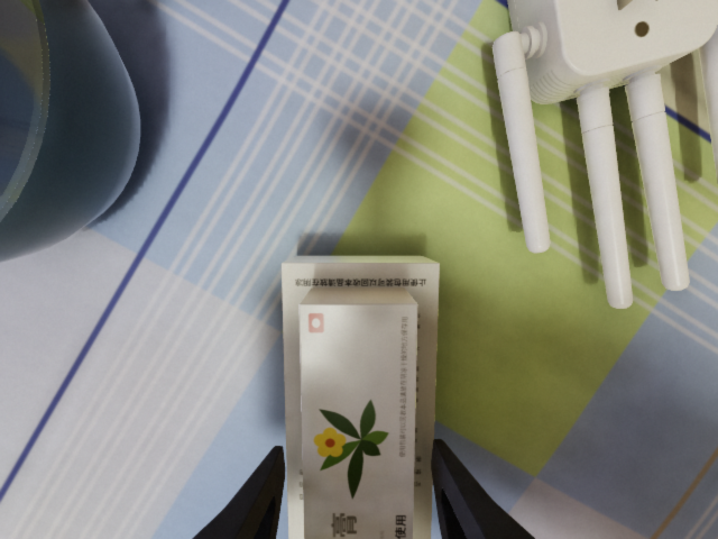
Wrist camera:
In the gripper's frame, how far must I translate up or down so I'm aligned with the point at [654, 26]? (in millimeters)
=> The TCP, moving up or down in the end effector's frame to center on the point at [654, 26], needs to go 145 millimetres up.
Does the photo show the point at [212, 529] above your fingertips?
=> No.
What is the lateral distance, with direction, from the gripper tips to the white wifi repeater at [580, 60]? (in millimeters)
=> For the fingers to line up with the white wifi repeater at [580, 60], the hand should shift 78 millimetres right.
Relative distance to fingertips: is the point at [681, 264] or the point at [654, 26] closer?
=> Checking the point at [681, 264] against the point at [654, 26], the one nearer my gripper is the point at [681, 264].
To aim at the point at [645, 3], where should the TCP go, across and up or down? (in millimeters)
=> The sideways and vertical offset from the gripper's axis to the point at [645, 3] is 100 millimetres right and 152 millimetres up.
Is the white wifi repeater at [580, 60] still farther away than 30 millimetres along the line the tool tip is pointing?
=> yes
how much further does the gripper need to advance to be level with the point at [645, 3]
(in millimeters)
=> Projected onto the approach axis, the distance from the fingertips to the point at [645, 3] comes to 51 millimetres.
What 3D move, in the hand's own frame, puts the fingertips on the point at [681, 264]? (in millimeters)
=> The hand-frame displacement from the fingertips to the point at [681, 264] is 131 millimetres right, 61 millimetres up and 37 millimetres forward.
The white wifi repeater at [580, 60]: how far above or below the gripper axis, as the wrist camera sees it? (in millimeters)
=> In the gripper's frame, the white wifi repeater at [580, 60]'s up/down displacement from the approach line is 134 millimetres up.
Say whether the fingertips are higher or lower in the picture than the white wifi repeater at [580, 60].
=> The fingertips are lower in the picture.
